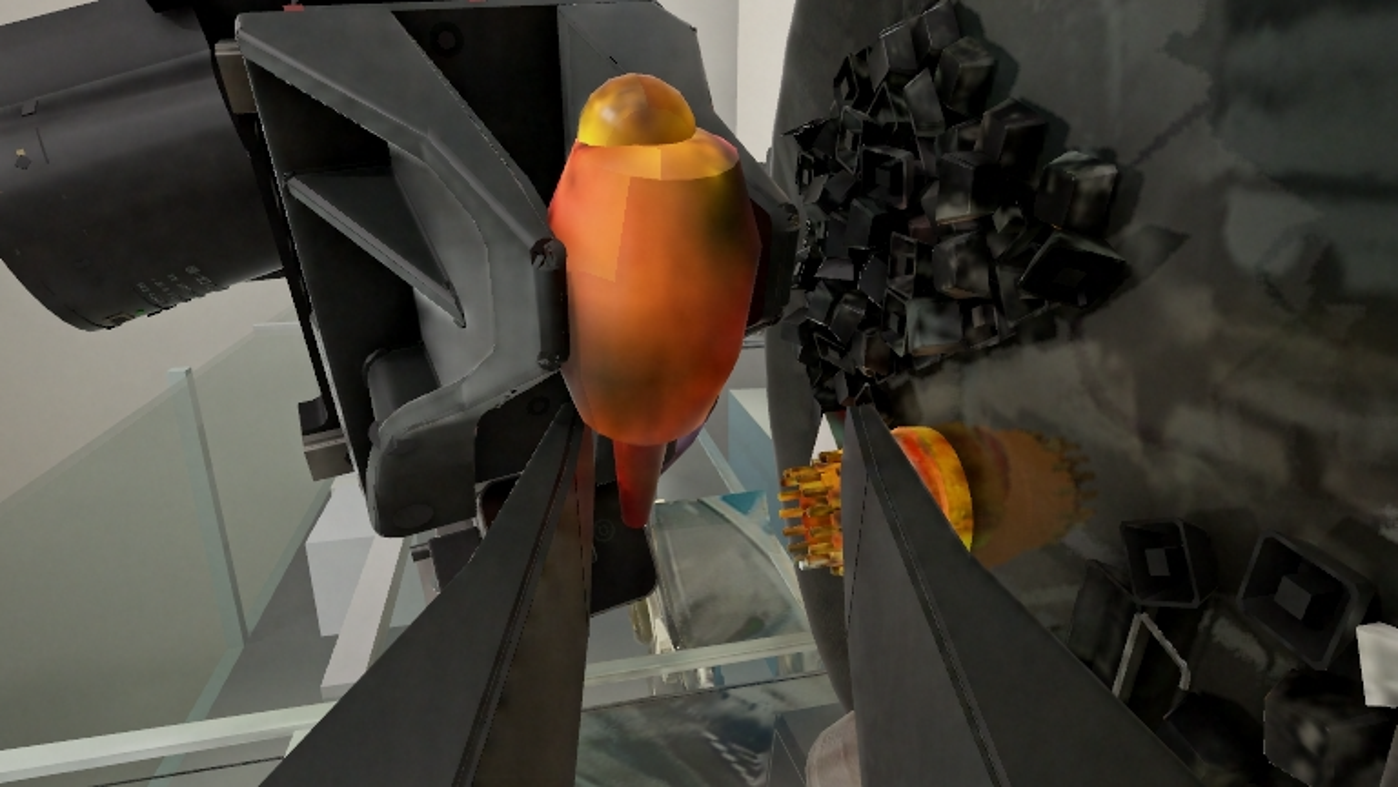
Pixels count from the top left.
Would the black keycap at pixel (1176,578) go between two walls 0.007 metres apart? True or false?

False

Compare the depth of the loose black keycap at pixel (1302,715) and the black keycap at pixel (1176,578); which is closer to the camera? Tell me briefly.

The loose black keycap is in front.

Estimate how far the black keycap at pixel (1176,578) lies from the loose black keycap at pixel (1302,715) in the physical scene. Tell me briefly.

Roughly 0.037 metres in a straight line.

